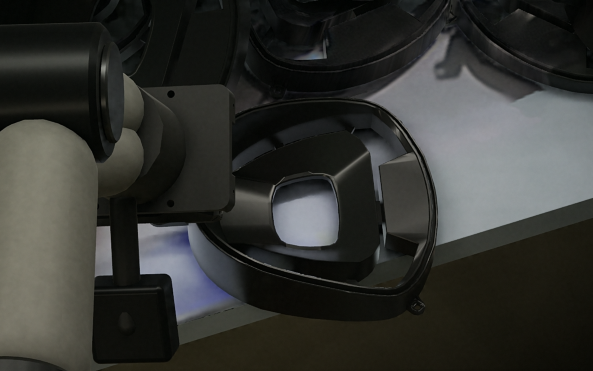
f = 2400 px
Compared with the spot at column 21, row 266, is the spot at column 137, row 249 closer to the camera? no
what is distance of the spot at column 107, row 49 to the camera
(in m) 1.07 m
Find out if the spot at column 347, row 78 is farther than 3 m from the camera no
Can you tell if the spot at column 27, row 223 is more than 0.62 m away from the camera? yes
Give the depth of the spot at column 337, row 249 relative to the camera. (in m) 1.34 m
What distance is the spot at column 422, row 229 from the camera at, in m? 1.35 m
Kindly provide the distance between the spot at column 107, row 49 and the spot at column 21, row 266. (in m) 0.12 m
